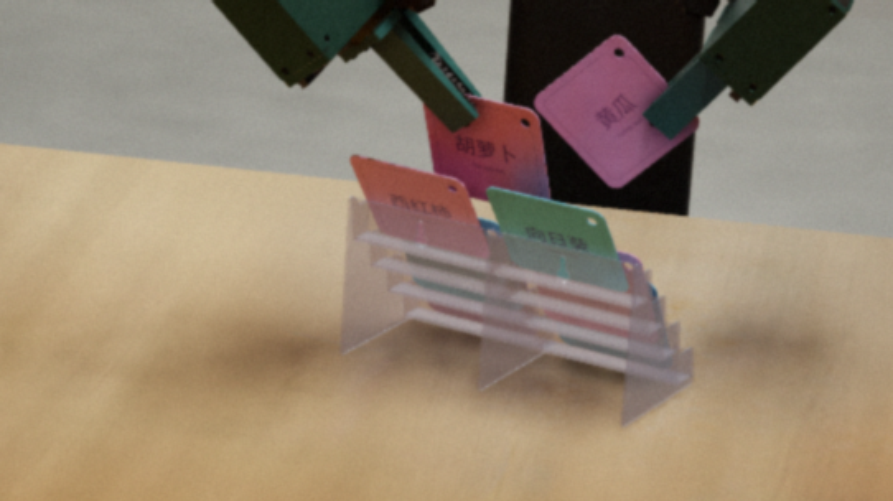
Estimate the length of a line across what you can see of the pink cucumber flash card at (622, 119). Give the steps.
Real size: about 8.0 cm
Endpoints: (574, 66), (658, 159)
Apparent size = sqrt((658 - 574)^2 + (159 - 66)^2) = 125 px
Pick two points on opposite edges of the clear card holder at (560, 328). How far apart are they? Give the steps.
Real size: about 22.4 cm
Endpoints: (344, 276), (693, 360)
Apparent size = sqrt((693 - 344)^2 + (360 - 276)^2) = 359 px
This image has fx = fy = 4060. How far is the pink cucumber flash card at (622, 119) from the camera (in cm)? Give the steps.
Depth = focal length * real size / apparent size = 4060 * 8.0 / 125 = 259.8 cm
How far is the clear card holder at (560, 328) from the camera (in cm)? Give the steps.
Depth = focal length * real size / apparent size = 4060 * 22.4 / 359 = 253.3 cm
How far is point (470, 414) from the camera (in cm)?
246.3
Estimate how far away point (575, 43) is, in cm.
290.5
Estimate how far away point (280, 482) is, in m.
2.342
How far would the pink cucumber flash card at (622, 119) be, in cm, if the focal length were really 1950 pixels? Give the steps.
Depth = focal length * real size / apparent size = 1950 * 8.0 / 125 = 124.8 cm
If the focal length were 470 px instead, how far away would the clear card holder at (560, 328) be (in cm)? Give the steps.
Depth = focal length * real size / apparent size = 470 * 22.4 / 359 = 29.3 cm
